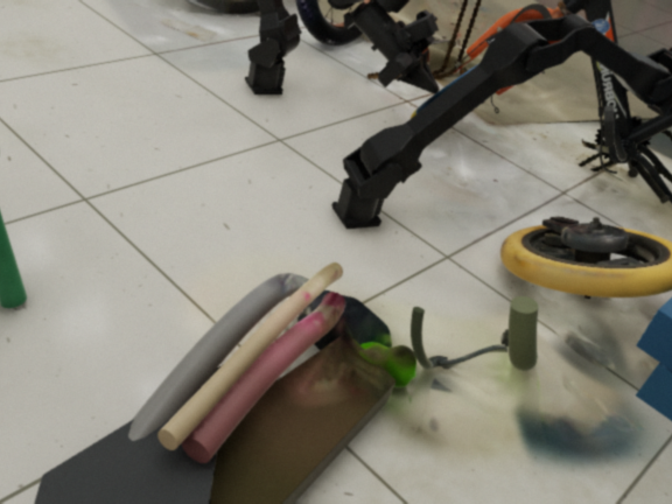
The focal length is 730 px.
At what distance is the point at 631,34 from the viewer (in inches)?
94.37

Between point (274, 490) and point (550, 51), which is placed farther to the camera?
point (550, 51)

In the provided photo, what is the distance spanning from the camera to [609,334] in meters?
1.114

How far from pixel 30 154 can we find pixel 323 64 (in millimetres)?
761

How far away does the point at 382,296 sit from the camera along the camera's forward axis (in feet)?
3.493

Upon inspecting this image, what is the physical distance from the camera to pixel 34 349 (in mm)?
843

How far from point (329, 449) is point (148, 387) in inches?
8.89

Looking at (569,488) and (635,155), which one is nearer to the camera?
(569,488)

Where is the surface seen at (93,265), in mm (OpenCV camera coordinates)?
(-331, 18, 981)

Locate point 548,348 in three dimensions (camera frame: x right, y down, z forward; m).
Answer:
(0.302, 0.137, 1.056)

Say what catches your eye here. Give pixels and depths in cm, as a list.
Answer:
- grey curved strip (202, 368): 76.2 cm
- yellow tire wheel (634, 278): 102.1 cm
- beige curved rod (172, 438): 65.1 cm

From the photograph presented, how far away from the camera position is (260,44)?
4.678 feet

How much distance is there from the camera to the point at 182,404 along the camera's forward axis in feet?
2.419

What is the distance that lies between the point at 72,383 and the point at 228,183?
0.489 metres

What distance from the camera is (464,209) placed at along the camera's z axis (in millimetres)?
1310

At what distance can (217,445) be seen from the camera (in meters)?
0.682

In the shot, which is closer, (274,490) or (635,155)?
(274,490)

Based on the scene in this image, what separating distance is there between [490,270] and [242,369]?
562 millimetres
